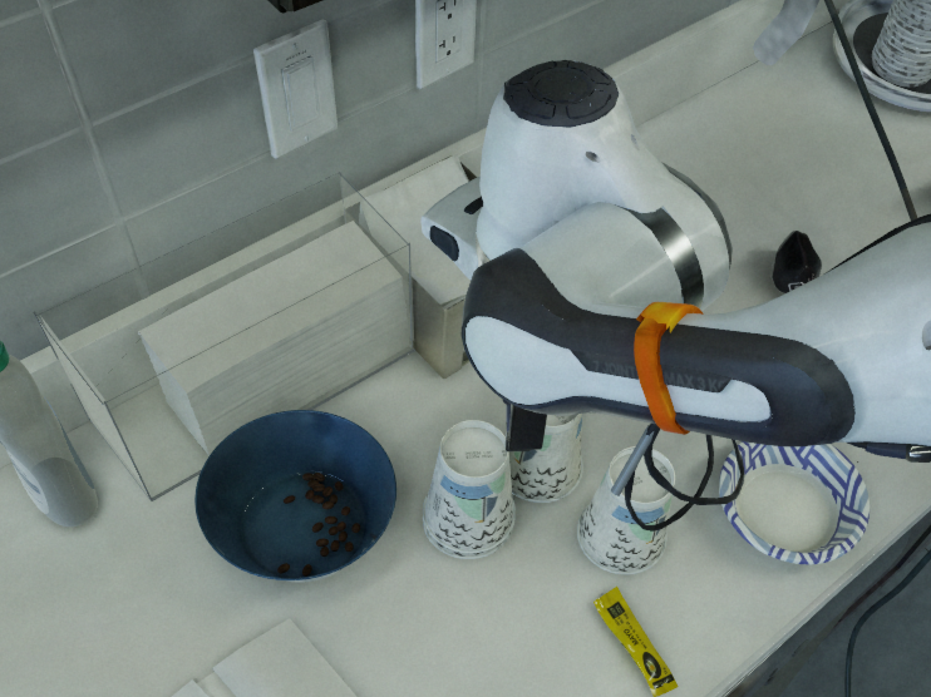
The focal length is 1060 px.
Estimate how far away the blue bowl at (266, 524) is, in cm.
92.4
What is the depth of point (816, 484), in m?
1.09
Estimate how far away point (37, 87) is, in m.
0.77
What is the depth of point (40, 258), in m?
0.88
